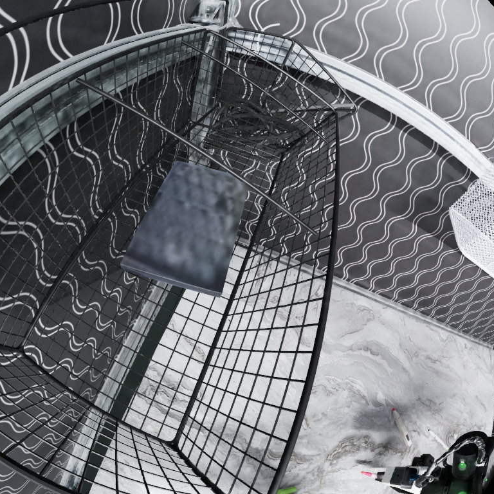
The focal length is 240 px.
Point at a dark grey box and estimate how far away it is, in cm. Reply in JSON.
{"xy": [175, 249], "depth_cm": 16.9}
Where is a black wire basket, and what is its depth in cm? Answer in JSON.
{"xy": [35, 98], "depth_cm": 6.5}
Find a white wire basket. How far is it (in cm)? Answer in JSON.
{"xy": [469, 256], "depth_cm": 20.4}
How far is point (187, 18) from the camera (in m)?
0.18
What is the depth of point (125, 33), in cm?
12.7
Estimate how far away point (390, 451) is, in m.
0.31
